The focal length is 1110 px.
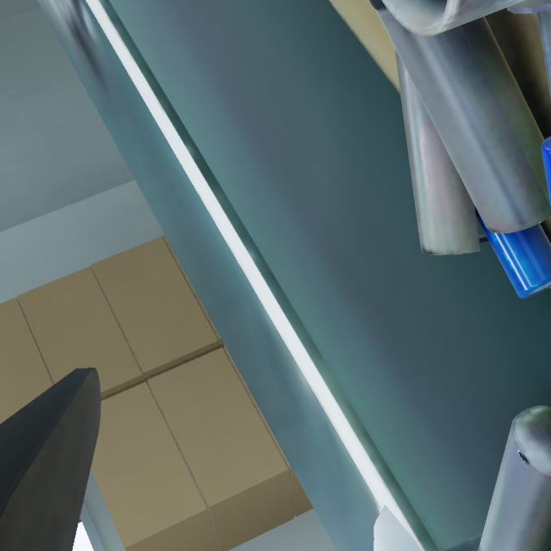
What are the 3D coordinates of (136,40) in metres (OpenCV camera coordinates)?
(-0.122, -0.206, 0.980)

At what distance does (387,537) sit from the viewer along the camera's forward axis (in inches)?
29.08

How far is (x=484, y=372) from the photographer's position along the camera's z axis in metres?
0.505

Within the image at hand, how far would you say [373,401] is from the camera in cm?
71.3

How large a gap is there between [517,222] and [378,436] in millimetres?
413

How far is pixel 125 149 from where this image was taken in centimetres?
125.5

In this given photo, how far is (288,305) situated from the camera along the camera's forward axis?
822 mm

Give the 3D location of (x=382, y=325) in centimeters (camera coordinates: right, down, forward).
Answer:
(6.1, 2.9, 62.7)

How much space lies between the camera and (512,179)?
1.108 ft

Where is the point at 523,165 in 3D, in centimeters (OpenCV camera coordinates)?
(7.6, -3.4, 33.7)

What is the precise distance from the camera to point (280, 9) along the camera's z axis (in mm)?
574

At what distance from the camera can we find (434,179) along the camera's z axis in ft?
1.247

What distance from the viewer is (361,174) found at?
55.7 cm

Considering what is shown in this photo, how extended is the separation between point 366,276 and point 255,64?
146 mm
